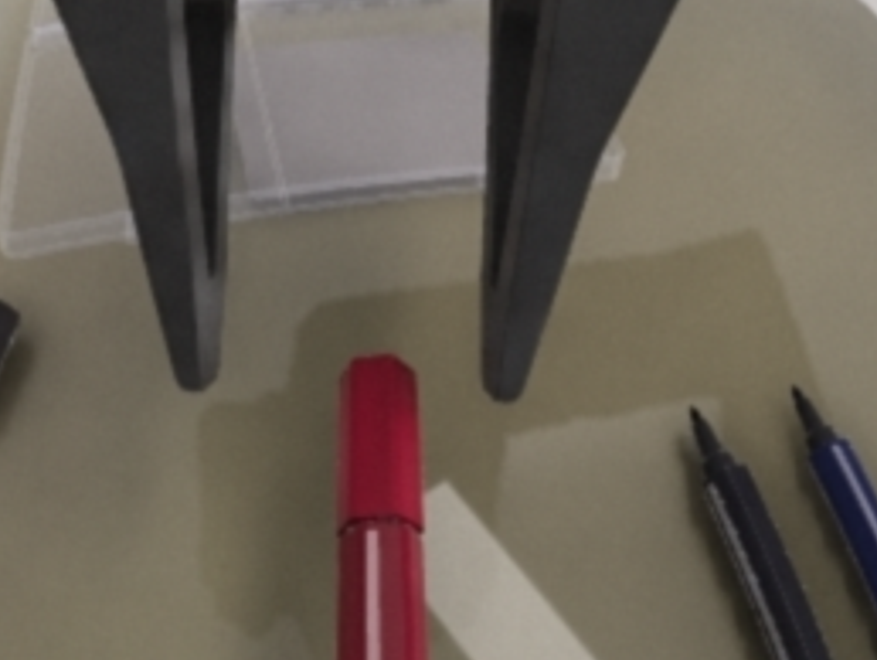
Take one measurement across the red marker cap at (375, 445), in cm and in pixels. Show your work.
Real size ≈ 1.1 cm
Opposite edges: (336, 445), (421, 445)
Size in pixels = 421 − 336 = 85 px
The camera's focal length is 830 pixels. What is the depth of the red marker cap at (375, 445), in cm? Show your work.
Depth = focal length × real size / size in pixels = 830 × 1.1 / 85 = 10.7 cm
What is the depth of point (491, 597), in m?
0.144
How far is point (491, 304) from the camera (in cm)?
11.3
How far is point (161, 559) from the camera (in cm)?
14.7
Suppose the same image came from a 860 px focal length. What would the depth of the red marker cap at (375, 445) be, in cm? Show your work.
Depth = focal length × real size / size in pixels = 860 × 1.1 / 85 = 11.1 cm
